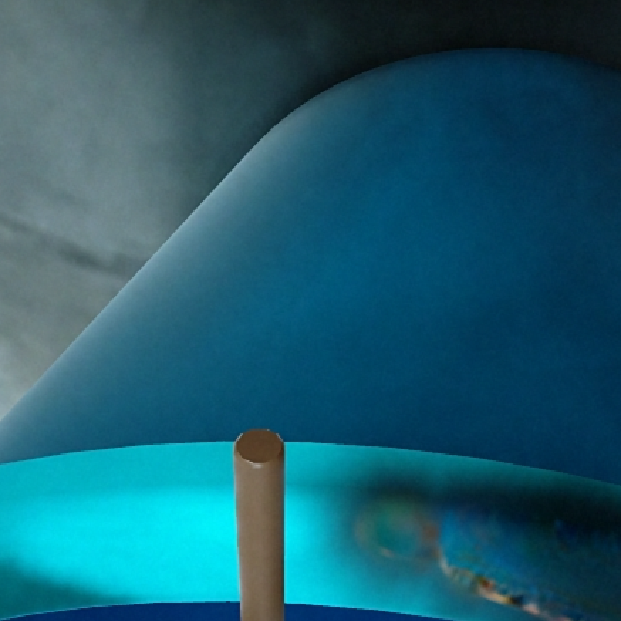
Of the tan skewer at pixel 259,564 and the spot at 151,162, the shallower in depth is the tan skewer at pixel 259,564.
Between the spot at 117,176 and the spot at 606,316, the one lying at greater depth is the spot at 117,176.
The distance from the camera to the spot at 182,118 comes out to 0.503 meters.
The camera is separated from the spot at 272,533 by 0.075 meters.
The camera is separated from the spot at 402,378 by 0.239 meters.
From the lens, the spot at 323,377 is about 0.243 meters away.
The 3D distance between the tan skewer at pixel 259,564 and the spot at 151,162 comes to 0.450 meters.
